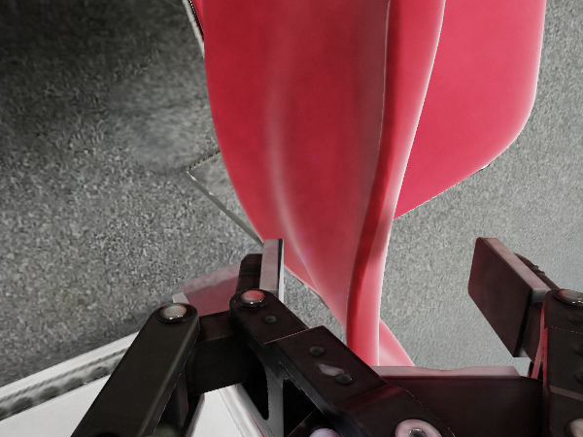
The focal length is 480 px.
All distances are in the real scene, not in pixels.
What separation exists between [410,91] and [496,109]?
565 mm

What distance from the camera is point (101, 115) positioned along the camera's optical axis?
829mm

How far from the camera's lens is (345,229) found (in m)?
0.241

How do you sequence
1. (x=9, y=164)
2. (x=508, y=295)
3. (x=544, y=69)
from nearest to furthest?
(x=508, y=295), (x=9, y=164), (x=544, y=69)

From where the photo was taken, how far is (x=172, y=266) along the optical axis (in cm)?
105.4

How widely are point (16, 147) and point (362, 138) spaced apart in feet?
2.488

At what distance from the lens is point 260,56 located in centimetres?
32.1

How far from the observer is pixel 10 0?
0.690 m

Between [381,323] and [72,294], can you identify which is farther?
[72,294]

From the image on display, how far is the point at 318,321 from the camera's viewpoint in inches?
55.45

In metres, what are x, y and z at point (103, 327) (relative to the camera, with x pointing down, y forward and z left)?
(0.238, 1.038, 0.409)

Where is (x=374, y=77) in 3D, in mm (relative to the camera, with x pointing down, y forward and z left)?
(-55, 186, -32)

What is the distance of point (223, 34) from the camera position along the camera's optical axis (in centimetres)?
33.7

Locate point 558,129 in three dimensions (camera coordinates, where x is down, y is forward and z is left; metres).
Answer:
(-0.291, 1.569, -0.873)

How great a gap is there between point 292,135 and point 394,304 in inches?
54.04

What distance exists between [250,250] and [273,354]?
3.460ft

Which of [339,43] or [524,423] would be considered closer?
[524,423]

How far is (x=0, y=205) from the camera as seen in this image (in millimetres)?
815

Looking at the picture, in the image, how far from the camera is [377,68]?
18.0 centimetres

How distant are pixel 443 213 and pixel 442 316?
1.599 ft

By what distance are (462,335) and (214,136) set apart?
1.429 meters

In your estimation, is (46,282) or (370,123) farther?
(46,282)

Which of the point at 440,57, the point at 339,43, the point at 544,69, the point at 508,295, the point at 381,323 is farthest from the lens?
the point at 544,69
